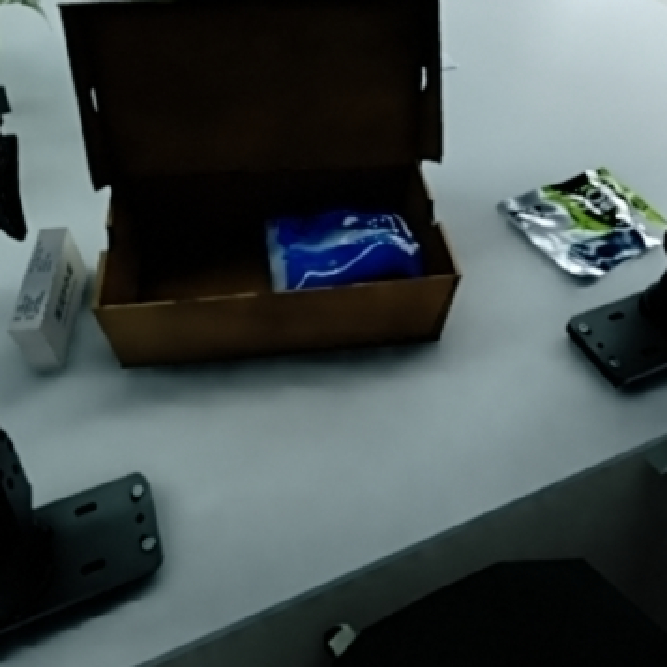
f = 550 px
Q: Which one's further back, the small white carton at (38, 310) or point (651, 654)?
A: Point (651, 654), by depth.
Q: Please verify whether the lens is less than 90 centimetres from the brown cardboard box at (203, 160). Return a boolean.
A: True
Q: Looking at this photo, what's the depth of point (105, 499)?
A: Estimated at 40 centimetres.
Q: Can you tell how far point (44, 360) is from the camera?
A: Close to 47 centimetres.
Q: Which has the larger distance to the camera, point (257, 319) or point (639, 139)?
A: Point (639, 139) is farther.
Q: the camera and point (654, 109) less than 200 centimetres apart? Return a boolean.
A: True
